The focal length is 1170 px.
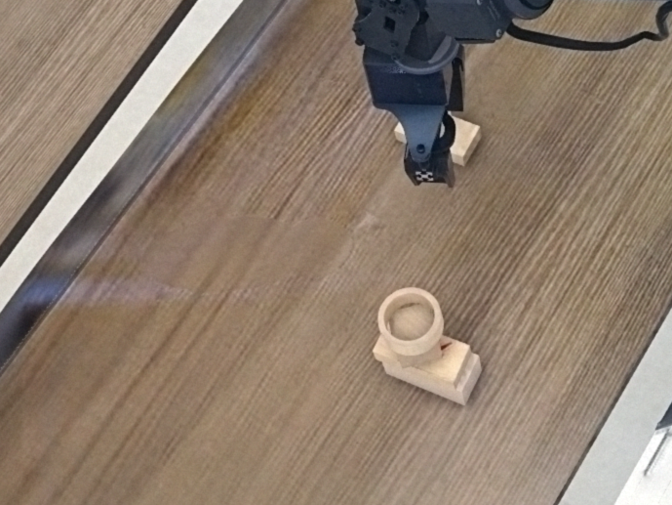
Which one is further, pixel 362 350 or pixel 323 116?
pixel 323 116

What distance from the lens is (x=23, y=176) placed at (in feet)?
2.641

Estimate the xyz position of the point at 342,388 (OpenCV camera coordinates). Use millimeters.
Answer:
(5, 97, 834)

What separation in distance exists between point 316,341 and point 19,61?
0.983ft

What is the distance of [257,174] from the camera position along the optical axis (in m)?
0.929

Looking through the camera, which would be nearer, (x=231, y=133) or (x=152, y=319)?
(x=152, y=319)

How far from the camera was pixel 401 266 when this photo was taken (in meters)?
0.868

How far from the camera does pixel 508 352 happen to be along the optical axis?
2.697ft

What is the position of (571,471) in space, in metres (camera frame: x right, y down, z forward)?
(0.156, 0.145, 0.777)

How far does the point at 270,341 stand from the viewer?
2.828 ft

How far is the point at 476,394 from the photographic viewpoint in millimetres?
813

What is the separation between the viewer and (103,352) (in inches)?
34.84

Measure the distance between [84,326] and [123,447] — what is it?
4.21 inches

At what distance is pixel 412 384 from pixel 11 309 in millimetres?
325

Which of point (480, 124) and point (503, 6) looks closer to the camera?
point (503, 6)

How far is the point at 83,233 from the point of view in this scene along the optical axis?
3.051 feet

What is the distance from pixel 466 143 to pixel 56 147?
304 millimetres
